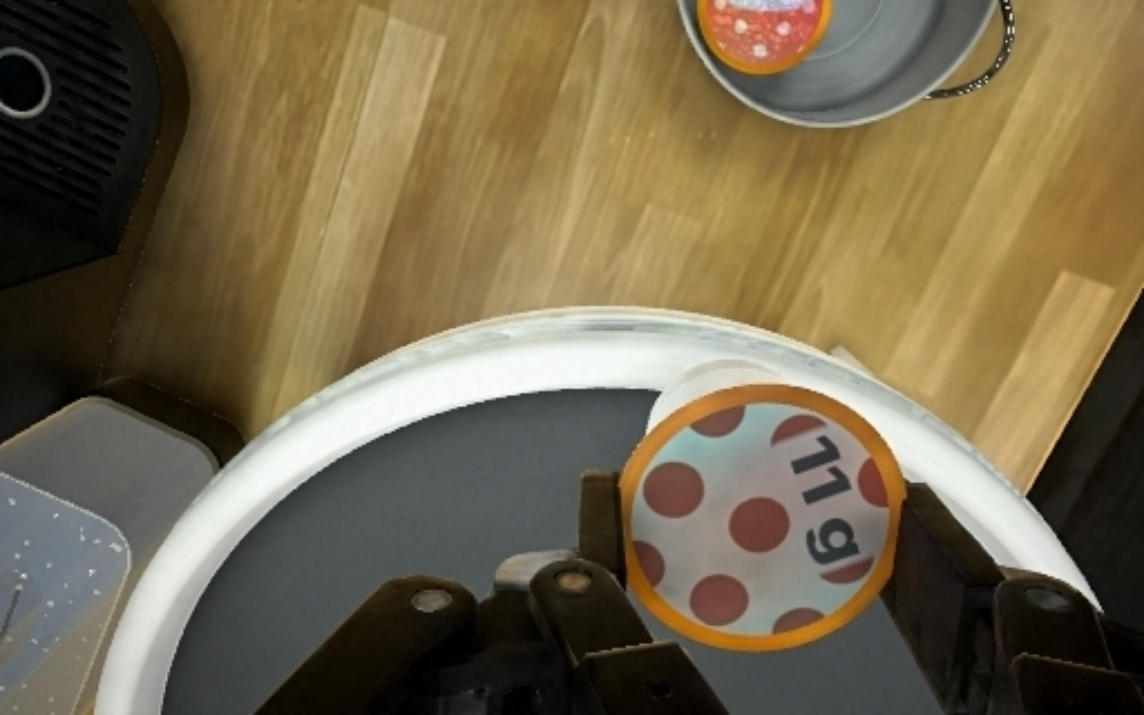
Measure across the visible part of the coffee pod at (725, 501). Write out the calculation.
Real span ≈ 5.1 cm
Endpoints: (630, 458), (890, 576)
Apparent span = √((890 − 630)² + (576 − 458)²) = 286 px
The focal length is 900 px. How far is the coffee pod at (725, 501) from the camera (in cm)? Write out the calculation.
Distance = focal length × real span ÷ apparent span = 900 × 5.1 ÷ 286 = 16.0 cm
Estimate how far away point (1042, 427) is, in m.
0.435
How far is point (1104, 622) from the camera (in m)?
0.124
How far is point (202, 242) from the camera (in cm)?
42.6
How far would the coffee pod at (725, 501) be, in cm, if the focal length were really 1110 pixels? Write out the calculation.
Distance = focal length × real span ÷ apparent span = 1110 × 5.1 ÷ 286 = 19.8 cm
